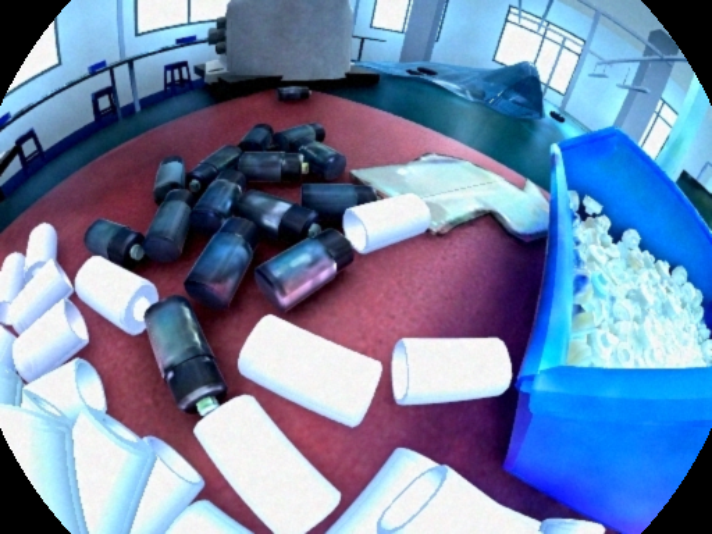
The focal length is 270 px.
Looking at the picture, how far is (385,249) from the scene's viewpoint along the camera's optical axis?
0.271 ft

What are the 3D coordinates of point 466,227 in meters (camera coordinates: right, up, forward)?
(0.043, 0.015, 0.098)

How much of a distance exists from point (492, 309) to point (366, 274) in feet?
0.131

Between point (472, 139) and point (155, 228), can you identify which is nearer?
point (155, 228)

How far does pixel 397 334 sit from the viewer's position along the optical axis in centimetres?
6.4

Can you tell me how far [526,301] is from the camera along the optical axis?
78 mm

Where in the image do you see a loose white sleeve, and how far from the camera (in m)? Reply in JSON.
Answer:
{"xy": [440, 369], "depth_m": 0.046}

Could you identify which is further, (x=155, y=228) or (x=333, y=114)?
(x=333, y=114)

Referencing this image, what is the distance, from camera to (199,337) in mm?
47

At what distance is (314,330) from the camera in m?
0.062

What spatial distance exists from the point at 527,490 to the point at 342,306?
68mm

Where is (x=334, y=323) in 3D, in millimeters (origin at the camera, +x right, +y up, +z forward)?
(-5, -14, 64)

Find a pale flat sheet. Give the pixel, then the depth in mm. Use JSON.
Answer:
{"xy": [419, 181], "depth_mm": 108}

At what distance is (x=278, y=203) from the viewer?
0.240ft

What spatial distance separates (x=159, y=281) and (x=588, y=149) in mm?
160

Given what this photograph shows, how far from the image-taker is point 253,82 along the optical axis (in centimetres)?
18.1

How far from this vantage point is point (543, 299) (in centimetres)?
2.6

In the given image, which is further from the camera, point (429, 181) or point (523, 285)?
point (429, 181)

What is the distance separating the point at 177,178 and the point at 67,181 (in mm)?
105
